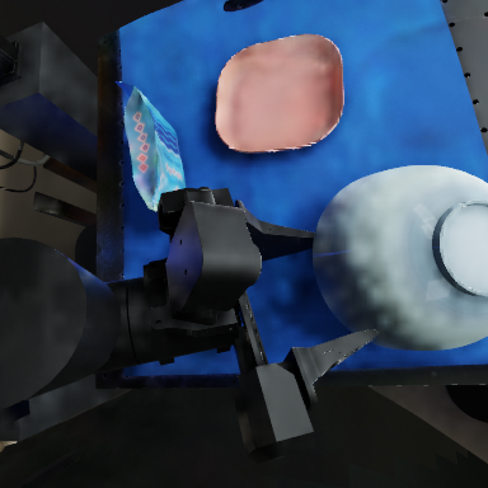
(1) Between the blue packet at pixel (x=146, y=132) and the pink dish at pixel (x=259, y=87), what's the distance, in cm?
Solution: Around 14.9 cm.
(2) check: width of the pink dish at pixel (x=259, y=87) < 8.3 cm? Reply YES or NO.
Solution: NO.
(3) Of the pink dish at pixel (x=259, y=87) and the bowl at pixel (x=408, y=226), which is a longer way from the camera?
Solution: The pink dish.
